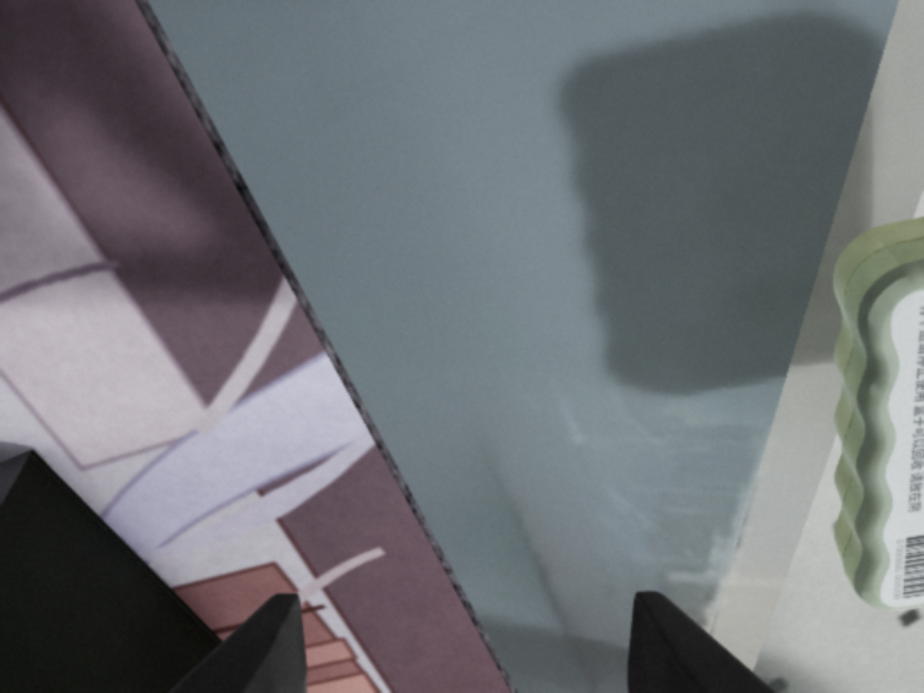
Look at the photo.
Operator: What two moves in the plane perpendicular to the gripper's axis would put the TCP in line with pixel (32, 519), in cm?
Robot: The gripper should go 7.8 cm to the left and 2.1 cm down.
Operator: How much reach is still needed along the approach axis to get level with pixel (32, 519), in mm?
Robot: Pixel (32, 519) is 53 mm ahead.
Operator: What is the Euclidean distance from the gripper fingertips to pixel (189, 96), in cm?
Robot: The fingertips are 8.6 cm from pixel (189, 96).
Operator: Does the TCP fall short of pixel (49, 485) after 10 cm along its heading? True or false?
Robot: False
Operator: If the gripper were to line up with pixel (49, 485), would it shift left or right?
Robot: Left, as far as I can tell.
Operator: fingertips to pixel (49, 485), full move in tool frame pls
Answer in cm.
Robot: Measured from the fingertips in the tool frame, pixel (49, 485) lies 7.8 cm to the left, 2.0 cm down and 6.2 cm forward.
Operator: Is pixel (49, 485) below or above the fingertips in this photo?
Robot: In the photo, pixel (49, 485) is above the fingertips.
